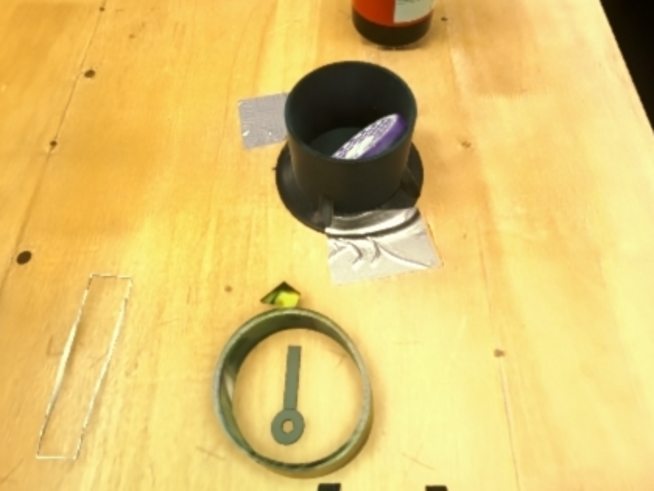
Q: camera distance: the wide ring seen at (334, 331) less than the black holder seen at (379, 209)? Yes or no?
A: Yes.
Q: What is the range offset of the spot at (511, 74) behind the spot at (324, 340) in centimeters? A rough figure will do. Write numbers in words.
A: Eight centimetres.
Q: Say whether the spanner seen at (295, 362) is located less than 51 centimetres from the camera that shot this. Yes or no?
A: Yes.
